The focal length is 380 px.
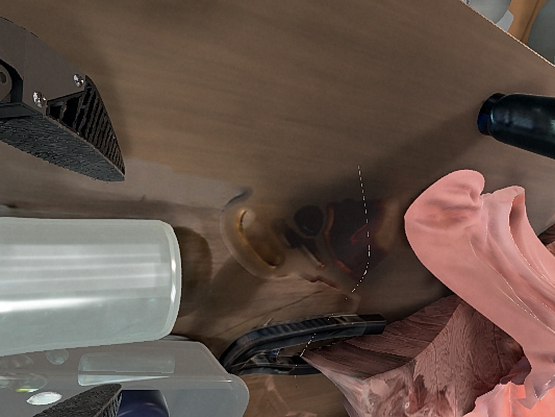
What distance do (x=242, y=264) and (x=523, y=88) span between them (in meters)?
0.294

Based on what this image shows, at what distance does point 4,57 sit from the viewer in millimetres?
103

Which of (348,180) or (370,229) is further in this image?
(370,229)

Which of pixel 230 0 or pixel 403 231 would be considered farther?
pixel 403 231

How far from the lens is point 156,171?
22.6 centimetres

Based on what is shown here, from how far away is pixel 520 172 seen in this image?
39.3 cm

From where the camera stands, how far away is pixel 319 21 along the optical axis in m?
0.234

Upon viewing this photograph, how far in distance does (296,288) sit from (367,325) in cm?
8.8

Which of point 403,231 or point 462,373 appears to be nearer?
point 403,231

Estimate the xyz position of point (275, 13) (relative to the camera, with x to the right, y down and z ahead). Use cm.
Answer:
(-0.1, -11.3, 22.1)

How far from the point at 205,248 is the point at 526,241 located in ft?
1.099

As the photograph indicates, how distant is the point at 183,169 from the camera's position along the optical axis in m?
0.233

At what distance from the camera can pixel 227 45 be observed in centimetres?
21.6

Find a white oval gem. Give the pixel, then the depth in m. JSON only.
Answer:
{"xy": [46, 396], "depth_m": 0.243}

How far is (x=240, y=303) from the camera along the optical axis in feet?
0.972

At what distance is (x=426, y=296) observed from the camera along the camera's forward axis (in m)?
0.407

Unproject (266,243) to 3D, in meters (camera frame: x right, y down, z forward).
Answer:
(-0.009, 0.026, 0.284)

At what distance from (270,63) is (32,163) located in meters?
0.143
